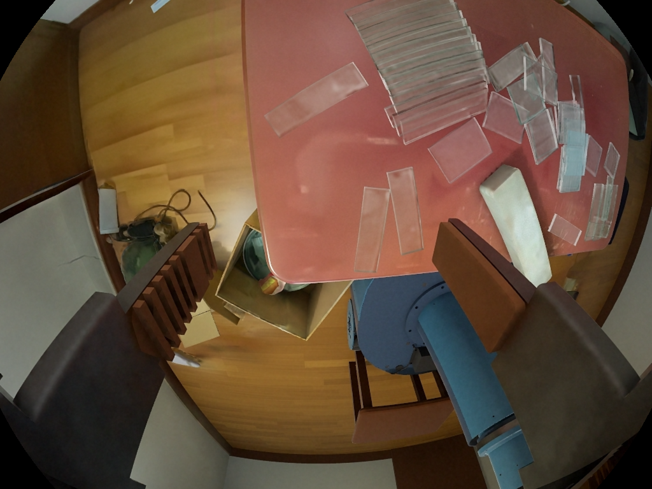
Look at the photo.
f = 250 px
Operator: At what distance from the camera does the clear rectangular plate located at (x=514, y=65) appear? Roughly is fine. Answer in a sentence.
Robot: The clear rectangular plate located at (x=514, y=65) lies at roughly 6 in from the camera.
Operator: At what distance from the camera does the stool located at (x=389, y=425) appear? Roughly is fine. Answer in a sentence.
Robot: The stool located at (x=389, y=425) lies at roughly 27 in from the camera.
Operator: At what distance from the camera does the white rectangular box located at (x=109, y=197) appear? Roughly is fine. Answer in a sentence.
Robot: The white rectangular box located at (x=109, y=197) lies at roughly 28 in from the camera.
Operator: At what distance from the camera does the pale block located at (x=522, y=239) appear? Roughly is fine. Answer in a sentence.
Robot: The pale block located at (x=522, y=239) lies at roughly 9 in from the camera.
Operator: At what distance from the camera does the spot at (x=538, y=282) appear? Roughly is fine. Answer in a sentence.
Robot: The spot at (x=538, y=282) lies at roughly 10 in from the camera.
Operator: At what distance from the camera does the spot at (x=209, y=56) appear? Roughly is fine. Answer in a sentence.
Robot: The spot at (x=209, y=56) lies at roughly 22 in from the camera.
